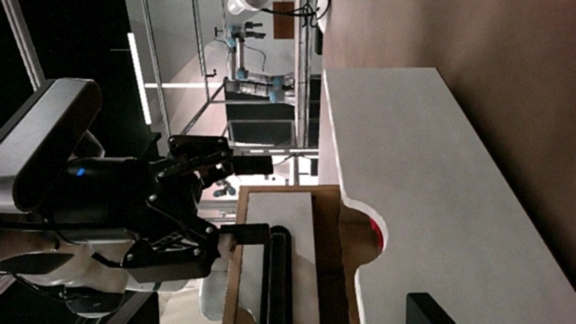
What is the depth value of the white desk lamp at [320, 6]?
(A) 102.6 cm (B) 206.7 cm
Answer: A
How much further away from here is the spot at pixel [264, 246] than the spot at pixel [370, 139]?
(A) 2.5 cm (B) 4.4 cm (C) 13.7 cm (D) 7.8 cm
Answer: C
farther from camera: the spot at pixel [361, 320] than the spot at pixel [382, 184]?
(A) No (B) Yes
Answer: A
Give me the range from the camera to the spot at pixel [167, 278].
(A) 11.2 cm (B) 23.0 cm
Answer: B
How far back from the lens is the spot at pixel [154, 283]?
(A) 77.9 cm (B) 149.9 cm
Answer: A
What depth does the camera see the spot at pixel [81, 235] at?
(A) 24.6 cm (B) 44.3 cm (C) 79.5 cm
Answer: A
How far off is the spot at pixel [154, 283] from the white desk lamp at [320, 6]?
(A) 339.4 cm (B) 97.2 cm (C) 634.2 cm (D) 181.6 cm
Answer: B
